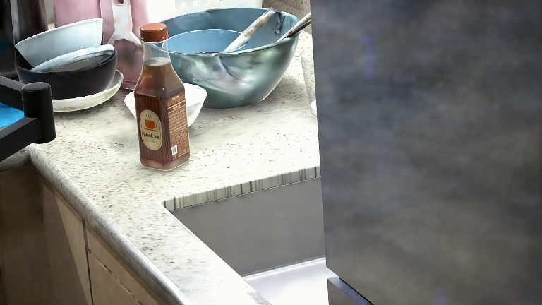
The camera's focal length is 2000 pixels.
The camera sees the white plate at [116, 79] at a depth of 3.33 metres.
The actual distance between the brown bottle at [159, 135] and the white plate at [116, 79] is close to 0.39 metres.
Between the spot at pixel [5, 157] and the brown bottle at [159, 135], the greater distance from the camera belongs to the brown bottle at [159, 135].
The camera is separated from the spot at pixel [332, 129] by 1.74 metres.
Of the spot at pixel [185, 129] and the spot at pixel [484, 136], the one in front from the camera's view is the spot at pixel [484, 136].
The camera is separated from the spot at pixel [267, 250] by 2.98 metres.
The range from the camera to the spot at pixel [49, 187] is 3.14 metres.
